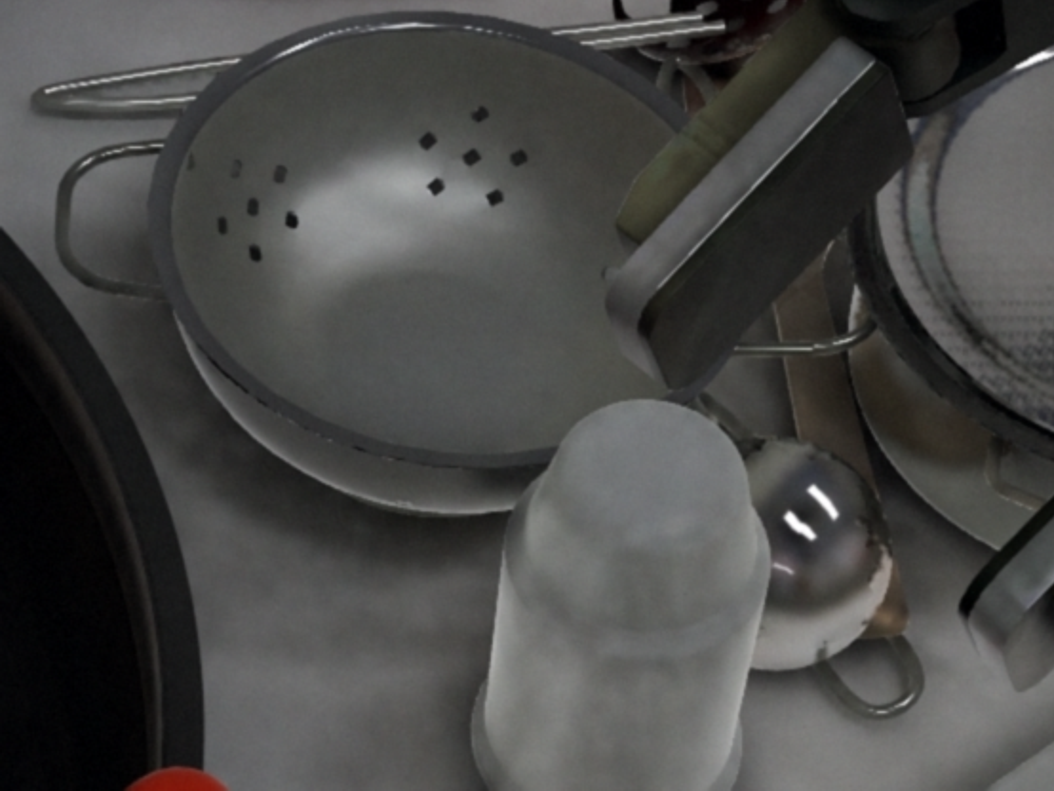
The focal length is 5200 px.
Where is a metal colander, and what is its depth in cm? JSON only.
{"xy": [366, 329], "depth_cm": 85.1}
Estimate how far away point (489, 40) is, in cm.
85.6
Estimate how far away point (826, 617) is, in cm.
81.7
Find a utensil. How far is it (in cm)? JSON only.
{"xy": [919, 677], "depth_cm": 82.7}
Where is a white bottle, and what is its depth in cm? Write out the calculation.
Location: (558, 691)
Edge pixels: (494, 627), (749, 668)
Size in the image = √((749 − 494)² + (668 − 627)²) = 258 px
Physical size ≈ 3.9 cm
Distance = focal length × physical size / size in the image = 5200 × 3.9 / 258 = 78.6 cm
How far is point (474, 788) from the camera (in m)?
0.81
